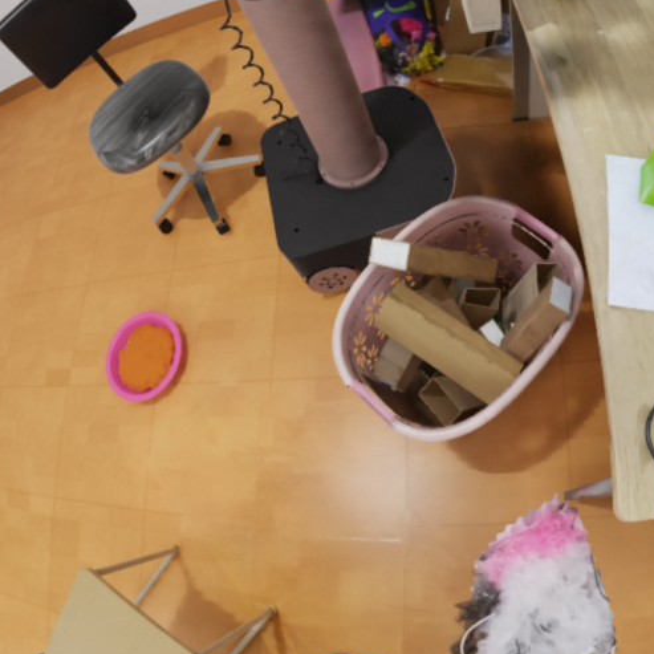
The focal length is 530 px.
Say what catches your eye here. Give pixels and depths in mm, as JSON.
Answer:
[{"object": "pink basin", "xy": [134, 365], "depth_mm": 1616}]

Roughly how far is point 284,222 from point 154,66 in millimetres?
701

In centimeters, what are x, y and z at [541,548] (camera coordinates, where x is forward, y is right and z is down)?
(98.9, 45.6, 47.0)

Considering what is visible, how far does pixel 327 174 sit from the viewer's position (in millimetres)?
1354

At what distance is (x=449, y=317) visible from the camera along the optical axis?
97.4 cm

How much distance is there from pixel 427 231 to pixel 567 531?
0.71m

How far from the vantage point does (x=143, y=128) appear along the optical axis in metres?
1.35

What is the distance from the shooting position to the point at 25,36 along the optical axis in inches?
47.33

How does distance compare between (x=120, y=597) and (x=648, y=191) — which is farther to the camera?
(x=120, y=597)

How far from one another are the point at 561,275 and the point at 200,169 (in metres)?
1.24

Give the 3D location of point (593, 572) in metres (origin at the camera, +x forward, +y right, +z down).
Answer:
(0.934, 0.563, 0.518)

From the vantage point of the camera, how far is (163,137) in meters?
1.33

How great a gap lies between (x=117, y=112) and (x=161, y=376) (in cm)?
82.8

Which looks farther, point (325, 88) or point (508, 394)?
point (325, 88)

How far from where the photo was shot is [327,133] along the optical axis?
115.2 cm

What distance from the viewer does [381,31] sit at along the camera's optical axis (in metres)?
1.65

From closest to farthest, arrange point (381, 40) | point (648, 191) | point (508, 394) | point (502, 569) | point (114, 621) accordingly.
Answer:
point (648, 191)
point (508, 394)
point (114, 621)
point (502, 569)
point (381, 40)

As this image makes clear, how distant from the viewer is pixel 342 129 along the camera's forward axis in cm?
114.4
